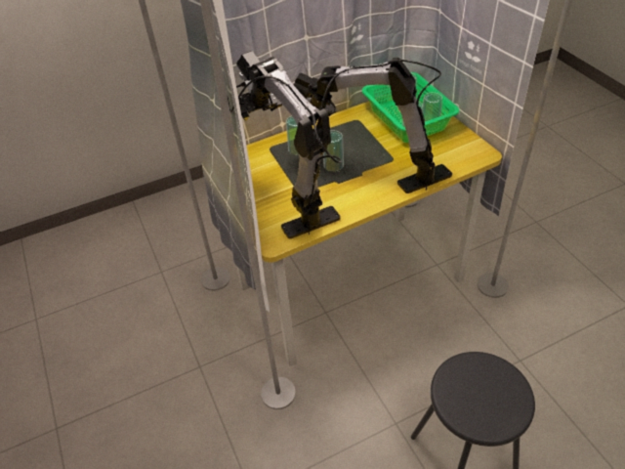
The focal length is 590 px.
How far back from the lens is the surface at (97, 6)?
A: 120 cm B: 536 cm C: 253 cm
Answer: C
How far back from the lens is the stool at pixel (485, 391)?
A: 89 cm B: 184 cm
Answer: B
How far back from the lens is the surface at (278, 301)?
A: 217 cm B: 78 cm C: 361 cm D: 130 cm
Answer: A
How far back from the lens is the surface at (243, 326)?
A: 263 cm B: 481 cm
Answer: A
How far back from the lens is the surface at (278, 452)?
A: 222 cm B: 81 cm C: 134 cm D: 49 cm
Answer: A
